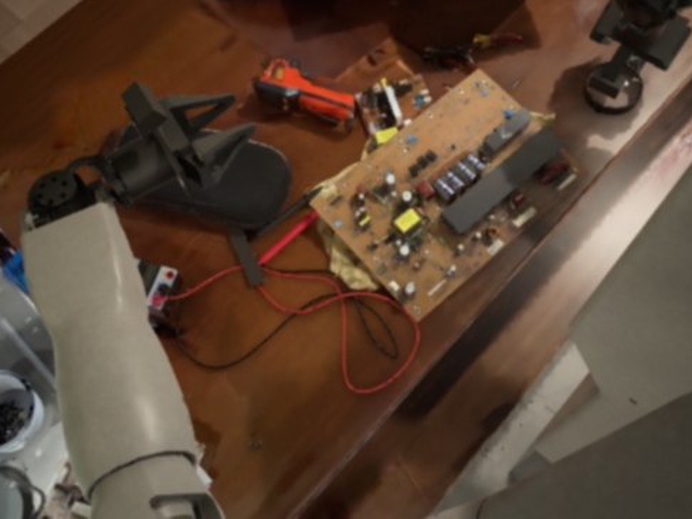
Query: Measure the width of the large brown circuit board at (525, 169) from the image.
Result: Close to 22.4 centimetres.
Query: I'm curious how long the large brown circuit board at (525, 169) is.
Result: Roughly 32.3 centimetres at its longest.
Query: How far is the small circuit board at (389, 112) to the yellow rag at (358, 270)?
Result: Approximately 25.7 centimetres.
